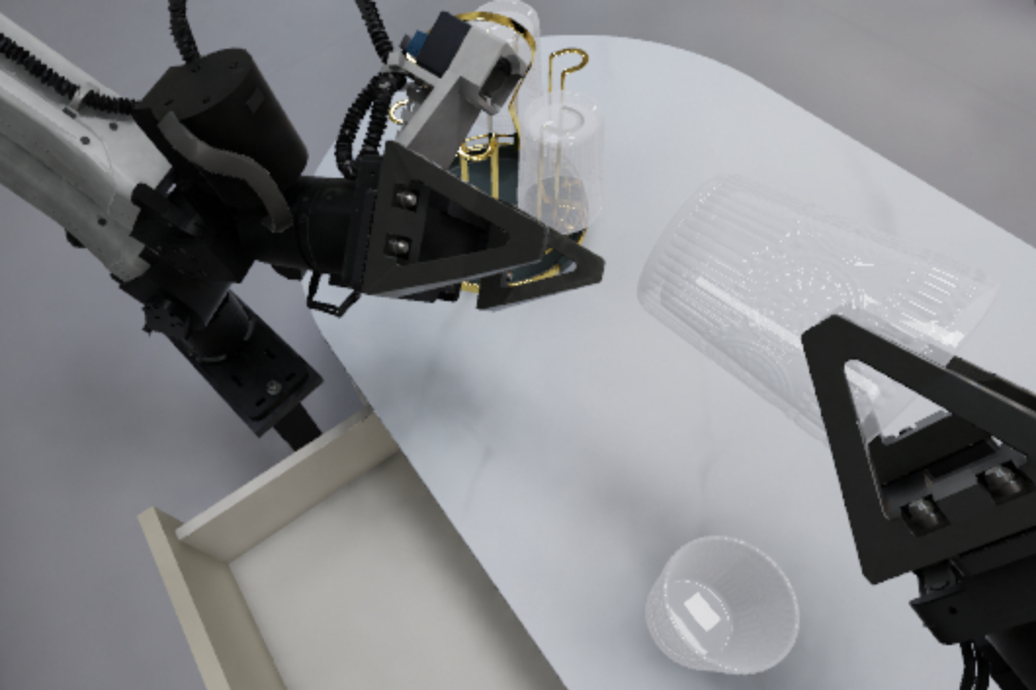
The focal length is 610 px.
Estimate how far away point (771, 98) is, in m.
0.720
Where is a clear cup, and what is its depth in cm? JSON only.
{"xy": [733, 610], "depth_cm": 44.4}
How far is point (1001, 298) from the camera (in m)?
0.561
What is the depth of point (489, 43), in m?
0.298
